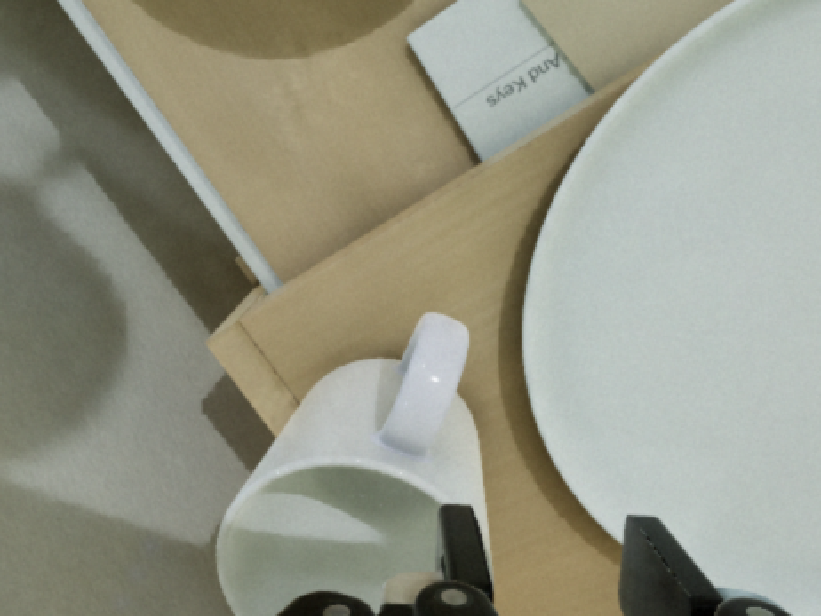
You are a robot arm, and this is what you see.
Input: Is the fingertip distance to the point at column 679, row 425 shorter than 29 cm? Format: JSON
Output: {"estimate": true}
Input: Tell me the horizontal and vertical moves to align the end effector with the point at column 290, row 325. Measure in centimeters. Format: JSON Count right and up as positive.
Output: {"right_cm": -8.1, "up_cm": 2.3}
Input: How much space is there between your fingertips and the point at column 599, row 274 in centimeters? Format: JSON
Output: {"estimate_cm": 14.6}
